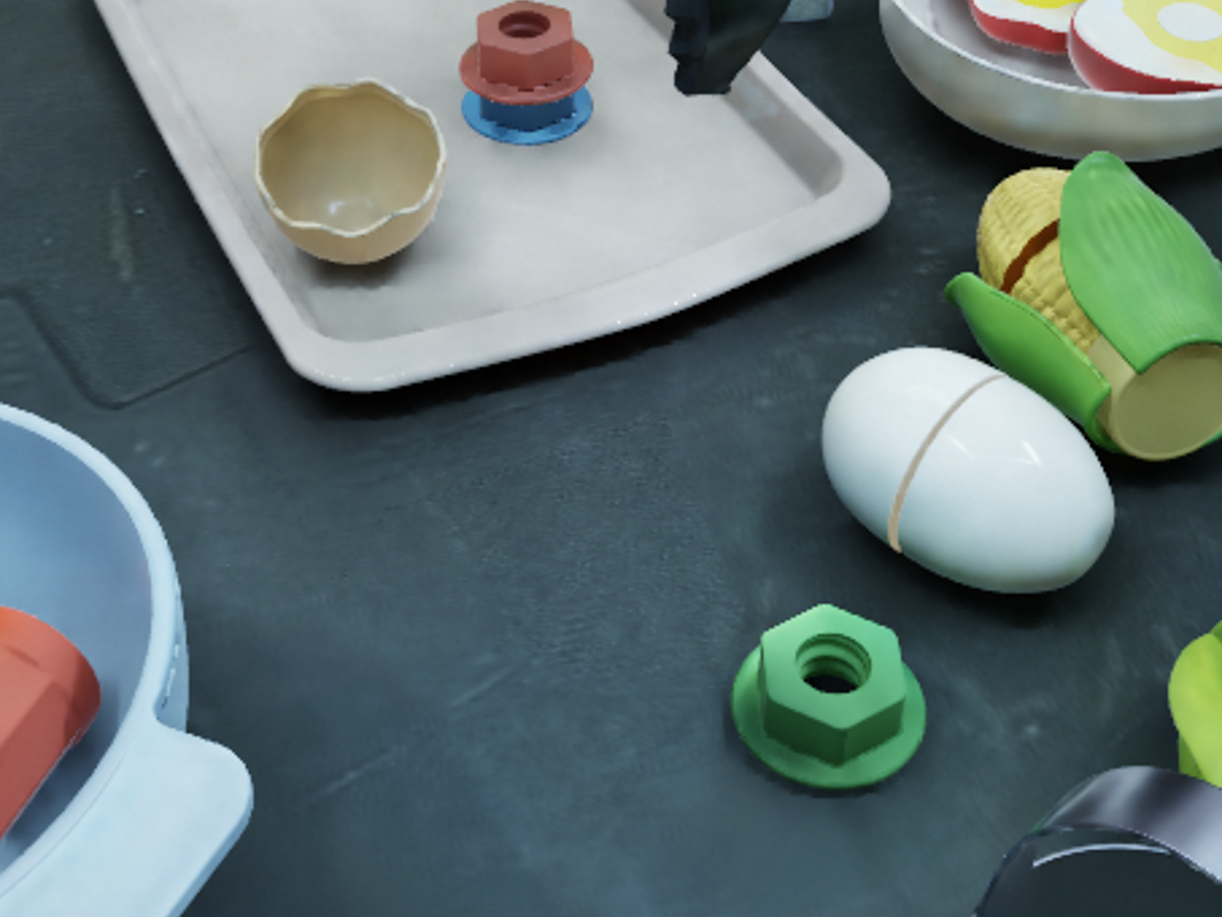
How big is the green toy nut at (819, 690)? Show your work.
Real span ≈ 3.1 cm
Edge pixels: (785, 620), (868, 787)
Span in the image = √((868 − 785)² + (787 − 620)²) = 186 px
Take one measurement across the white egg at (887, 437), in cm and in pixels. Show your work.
Real span ≈ 3.4 cm
Edge pixels: (846, 506), (941, 350)
Span in the image = √((941 − 846)² + (506 − 350)²) = 183 px
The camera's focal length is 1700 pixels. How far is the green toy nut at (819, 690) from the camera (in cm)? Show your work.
Distance = focal length × real span ÷ span in the image = 1700 × 3.1 ÷ 186 = 28.3 cm
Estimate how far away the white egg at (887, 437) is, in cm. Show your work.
Distance = focal length × real span ÷ span in the image = 1700 × 3.4 ÷ 183 = 31.6 cm
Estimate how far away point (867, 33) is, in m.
0.475
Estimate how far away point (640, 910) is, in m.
0.273
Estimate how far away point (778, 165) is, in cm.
42.5
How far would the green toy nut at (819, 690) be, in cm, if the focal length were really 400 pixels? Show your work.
Distance = focal length × real span ÷ span in the image = 400 × 3.1 ÷ 186 = 6.7 cm
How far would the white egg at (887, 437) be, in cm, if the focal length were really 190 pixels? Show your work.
Distance = focal length × real span ÷ span in the image = 190 × 3.4 ÷ 183 = 3.5 cm
